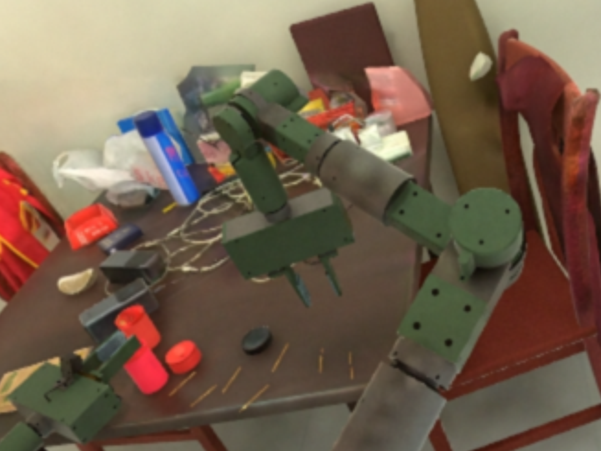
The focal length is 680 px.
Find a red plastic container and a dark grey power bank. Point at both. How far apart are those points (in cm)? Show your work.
Red plastic container: at (83, 223), depth ≈ 159.0 cm
Dark grey power bank: at (142, 267), depth ≈ 132.4 cm
Offset in the image plane ≈ 25.3 cm
Depth offset = 159.0 − 132.4 = 26.6 cm
Straight-line distance = √(offset in the image plane² + depth offset²) = √(25.3² + 26.6²) = 36.7 cm
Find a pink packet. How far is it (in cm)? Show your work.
Position in the image: (408, 91)
Edges: (394, 66), (406, 122)
Size in pixels = √((406 − 394)² + (122 − 66)²) = 57 px
Real size ≈ 14.0 cm
Distance = focal length × real size / size in pixels = 680 × 14.0 / 57 = 167.0 cm
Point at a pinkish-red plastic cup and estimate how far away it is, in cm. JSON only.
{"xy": [140, 369], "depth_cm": 105.1}
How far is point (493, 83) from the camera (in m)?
1.509
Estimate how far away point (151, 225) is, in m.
1.576
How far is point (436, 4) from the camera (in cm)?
142.3
